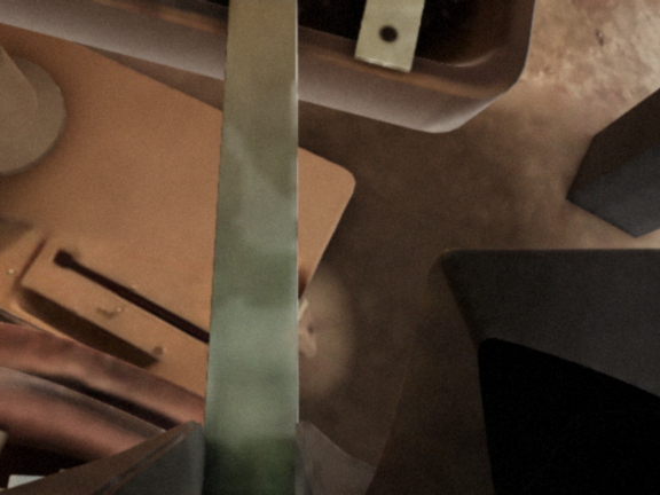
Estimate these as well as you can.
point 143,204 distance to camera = 94.2 cm
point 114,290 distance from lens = 90.6 cm
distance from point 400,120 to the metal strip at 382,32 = 4.6 cm
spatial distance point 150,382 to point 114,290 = 74.2 cm
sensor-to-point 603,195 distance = 107.2 cm
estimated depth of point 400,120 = 25.7 cm
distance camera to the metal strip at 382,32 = 21.8 cm
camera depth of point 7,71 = 80.5 cm
